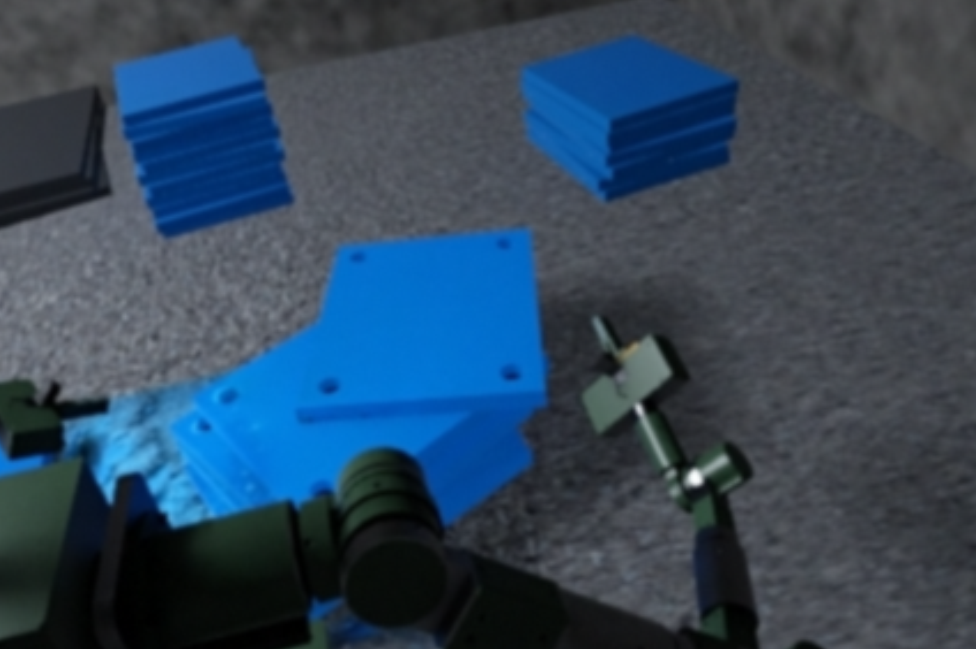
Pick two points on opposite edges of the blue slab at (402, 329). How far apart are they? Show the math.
Actual span ~ 41.3 cm
Endpoints: (315, 337), (538, 317)
Span in pixels = sqrt((538 - 315)**2 + (337 - 317)**2) = 224 px
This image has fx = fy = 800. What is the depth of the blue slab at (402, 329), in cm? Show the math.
Distance = focal length * actual span / span in pixels = 800 * 41.3 / 224 = 147.5 cm
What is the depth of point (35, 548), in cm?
59.6
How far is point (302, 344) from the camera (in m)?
1.536
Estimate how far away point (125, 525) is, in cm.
62.5
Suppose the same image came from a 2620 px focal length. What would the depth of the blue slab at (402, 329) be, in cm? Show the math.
Distance = focal length * actual span / span in pixels = 2620 * 41.3 / 224 = 483.1 cm
